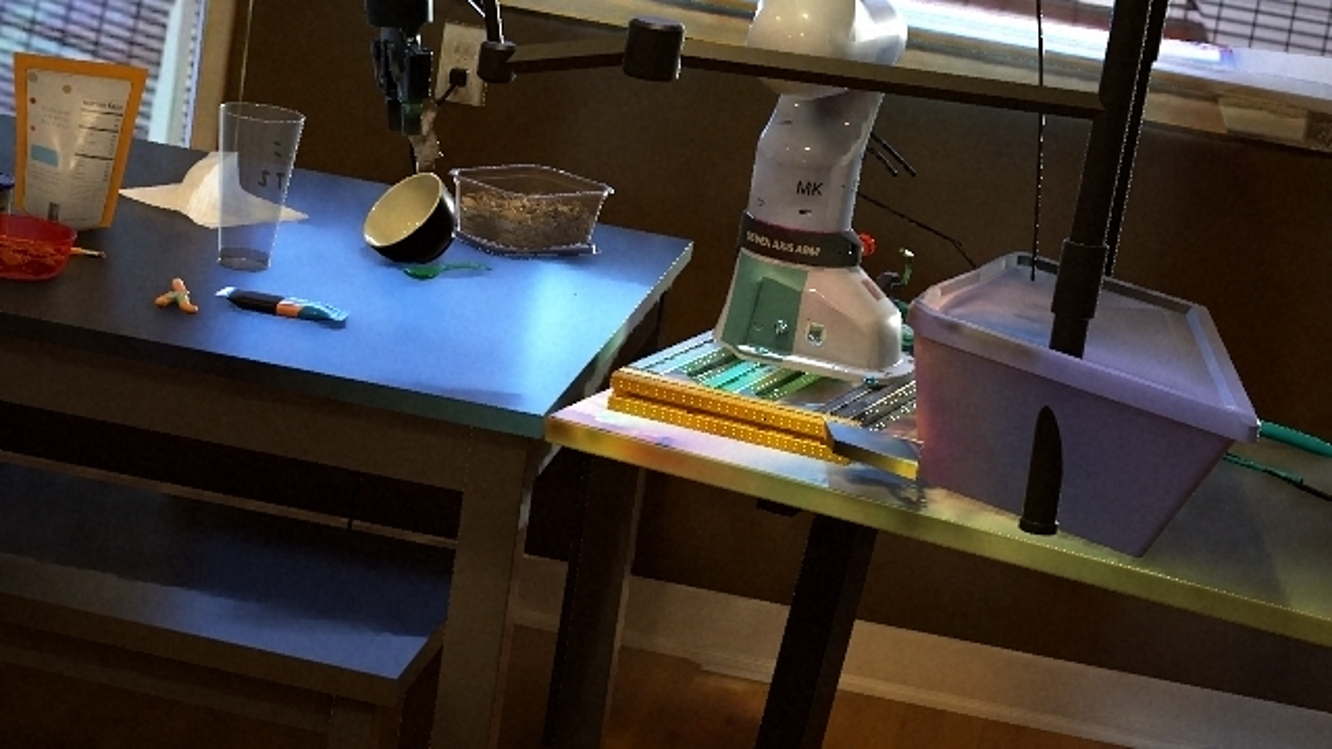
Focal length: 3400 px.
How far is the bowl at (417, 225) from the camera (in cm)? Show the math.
Physical size: about 10.5 cm
Edge pixels: (382, 255), (447, 190)
Size in the image = sqrt((447 - 382)^2 + (255 - 190)^2) = 92 px
Distance from the camera = focal length * physical size / size in the image = 3400 * 10.5 / 92 = 388.0 cm
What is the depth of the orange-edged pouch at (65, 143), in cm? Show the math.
Physical size: about 12.4 cm
Edge pixels: (17, 137), (128, 151)
Size in the image = sqrt((128 - 17)^2 + (151 - 137)^2) = 112 px
Distance from the camera = focal length * physical size / size in the image = 3400 * 12.4 / 112 = 376.4 cm
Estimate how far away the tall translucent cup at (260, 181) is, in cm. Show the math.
Physical size: about 18.9 cm
Edge pixels: (259, 272), (261, 104)
Size in the image = sqrt((261 - 259)^2 + (272 - 104)^2) = 168 px
Distance from the camera = focal length * physical size / size in the image = 3400 * 18.9 / 168 = 382.5 cm
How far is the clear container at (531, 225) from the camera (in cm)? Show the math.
Physical size: about 17.1 cm
Edge pixels: (457, 208), (598, 208)
Size in the image = 598 - 457 = 141 px
Distance from the camera = focal length * physical size / size in the image = 3400 * 17.1 / 141 = 412.3 cm
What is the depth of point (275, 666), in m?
3.38
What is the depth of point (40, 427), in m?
5.13
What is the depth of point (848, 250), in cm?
357.8
